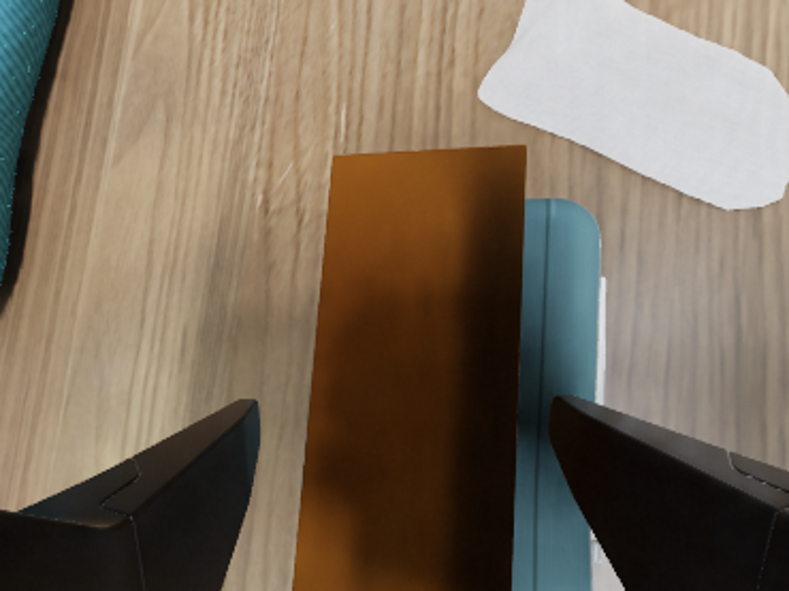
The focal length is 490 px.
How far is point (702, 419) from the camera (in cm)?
15.0
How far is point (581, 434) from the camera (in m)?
0.09
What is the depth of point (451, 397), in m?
0.09
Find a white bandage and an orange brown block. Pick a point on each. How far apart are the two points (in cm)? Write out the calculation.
White bandage: pixel (734, 129), depth ≈ 15.7 cm
Orange brown block: pixel (440, 530), depth ≈ 8.9 cm
Gap in the image plane ≈ 14.5 cm
Depth gap = 15.7 - 8.9 = 6.8 cm
Distance = √(gap in the image plane² + depth gap²) = √(14.5² + 6.8²) = 16.0 cm
